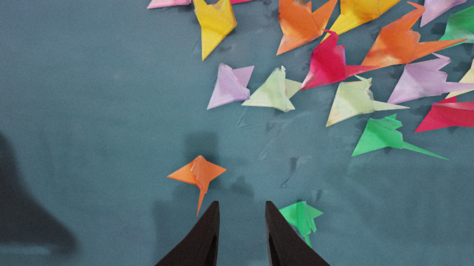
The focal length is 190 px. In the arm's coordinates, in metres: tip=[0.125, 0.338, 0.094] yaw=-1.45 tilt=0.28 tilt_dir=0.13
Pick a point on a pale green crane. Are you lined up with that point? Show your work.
Pale green crane: pixel (276, 85)
Where the gripper would land: (242, 163)
Offset right in the picture ≈ 0.031 m
Offset up in the picture ≈ 0.074 m
Picture right, in the arm's axes = (cos(yaw), sin(yaw)) = (cos(-1.45), sin(-1.45)) = (0.121, -0.993)
Picture up, in the arm's axes = (-sin(yaw), cos(yaw)) = (0.993, 0.121)
Move = offset right × picture right + offset up × picture up = 0.031 × (0.121, -0.993) + 0.074 × (0.993, 0.121) = (0.077, -0.022) m
New position = tip + move = (0.125, 0.338) + (0.077, -0.022) = (0.202, 0.316) m
Distance to move = √(0.077² + (-0.022)²) = 0.080 m
Lined up (within 0.02 m)? 0.080 ≥ 0.02, so no
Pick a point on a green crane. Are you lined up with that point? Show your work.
Green crane: pixel (386, 127)
Where the gripper would land: (242, 163)
Offset right in the picture ≈ 0.116 m
Offset up in the picture ≈ 0.036 m
Picture right, in the arm's axes = (cos(yaw), sin(yaw)) = (cos(-1.45), sin(-1.45)) = (0.121, -0.993)
Picture up, in the arm's axes = (-sin(yaw), cos(yaw)) = (0.993, 0.121)
Move = offset right × picture right + offset up × picture up = 0.116 × (0.121, -0.993) + 0.036 × (0.993, 0.121) = (0.050, -0.111) m
New position = tip + move = (0.125, 0.338) + (0.050, -0.111) = (0.175, 0.227) m
Distance to move = √(0.050² + (-0.111)²) = 0.122 m
Lined up (within 0.02 m)? 0.122 ≥ 0.02, so no
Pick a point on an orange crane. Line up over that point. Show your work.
Orange crane: pixel (199, 172)
Where the gripper would land: (242, 163)
Offset right in the picture ≈ -0.037 m
Offset up in the picture ≈ 0.000 m
Picture right, in the arm's axes = (cos(yaw), sin(yaw)) = (cos(-1.45), sin(-1.45)) = (0.121, -0.993)
Picture up, in the arm's axes = (-sin(yaw), cos(yaw)) = (0.993, 0.121)
Move = offset right × picture right + offset up × picture up = -0.037 × (0.121, -0.993) + 0.000 × (0.993, 0.121) = (-0.004, 0.037) m
New position = tip + move = (0.125, 0.338) + (-0.004, 0.037) = (0.121, 0.375) m
Distance to move = √((-0.004)² + 0.037²) = 0.037 m
Already lined up (within 0.02 m)? 0.037 ≥ 0.02, so no
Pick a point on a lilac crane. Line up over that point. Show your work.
Lilac crane: pixel (426, 82)
Where the gripper would land: (242, 163)
Offset right in the picture ≈ 0.153 m
Offset up in the picture ≈ 0.073 m
Picture right, in the arm's axes = (cos(yaw), sin(yaw)) = (cos(-1.45), sin(-1.45)) = (0.121, -0.993)
Picture up, in the arm's axes = (-sin(yaw), cos(yaw)) = (0.993, 0.121)
Move = offset right × picture right + offset up × picture up = 0.153 × (0.121, -0.993) + 0.073 × (0.993, 0.121) = (0.091, -0.143) m
New position = tip + move = (0.125, 0.338) + (0.091, -0.143) = (0.216, 0.195) m
Distance to move = √(0.091² + (-0.143)²) = 0.169 m
Already lined up (within 0.02 m)? 0.169 ≥ 0.02, so no
